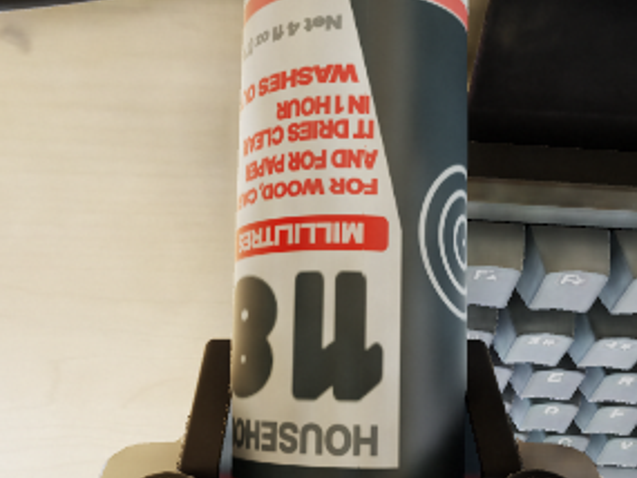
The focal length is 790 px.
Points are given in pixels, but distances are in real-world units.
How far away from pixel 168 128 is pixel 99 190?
2.9 cm

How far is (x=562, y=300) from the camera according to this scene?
0.18m

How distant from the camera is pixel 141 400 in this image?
0.28 meters

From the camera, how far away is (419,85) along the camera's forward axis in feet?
0.42

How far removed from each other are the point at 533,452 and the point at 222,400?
0.167ft

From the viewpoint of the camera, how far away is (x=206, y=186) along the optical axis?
20.7 centimetres

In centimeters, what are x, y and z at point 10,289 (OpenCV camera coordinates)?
(-9.2, 1.5, 23.7)

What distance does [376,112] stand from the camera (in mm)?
126

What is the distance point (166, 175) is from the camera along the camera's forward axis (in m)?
0.20

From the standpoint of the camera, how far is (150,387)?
10.70 inches

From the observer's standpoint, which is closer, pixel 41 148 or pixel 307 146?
pixel 307 146

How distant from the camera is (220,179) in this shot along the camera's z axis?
8.10 inches

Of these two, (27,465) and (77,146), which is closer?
(77,146)

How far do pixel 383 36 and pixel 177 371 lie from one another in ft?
0.55

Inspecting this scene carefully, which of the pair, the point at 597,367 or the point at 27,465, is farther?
the point at 27,465

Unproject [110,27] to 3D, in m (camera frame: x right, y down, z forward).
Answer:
(-0.045, -0.046, 0.176)

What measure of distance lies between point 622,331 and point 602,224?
3.1 centimetres
